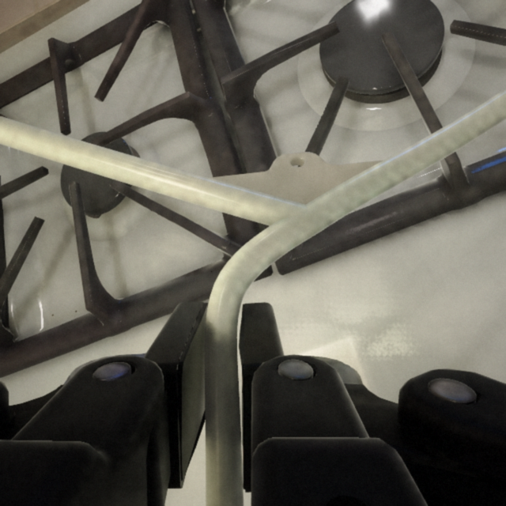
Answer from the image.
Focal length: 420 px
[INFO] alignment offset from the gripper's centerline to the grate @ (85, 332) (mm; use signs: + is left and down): [107, 61]
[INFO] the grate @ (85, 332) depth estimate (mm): 287
